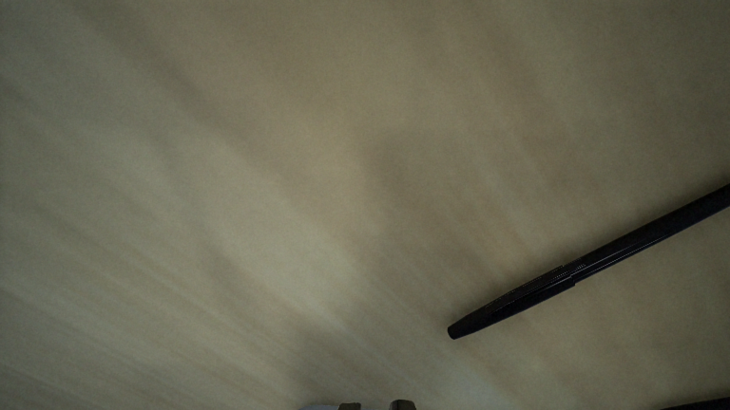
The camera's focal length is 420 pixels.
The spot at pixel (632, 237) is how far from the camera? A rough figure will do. 17 cm
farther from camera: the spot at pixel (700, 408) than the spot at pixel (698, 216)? yes
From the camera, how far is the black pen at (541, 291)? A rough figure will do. 18 cm
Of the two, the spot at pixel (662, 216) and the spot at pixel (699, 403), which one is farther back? the spot at pixel (699, 403)
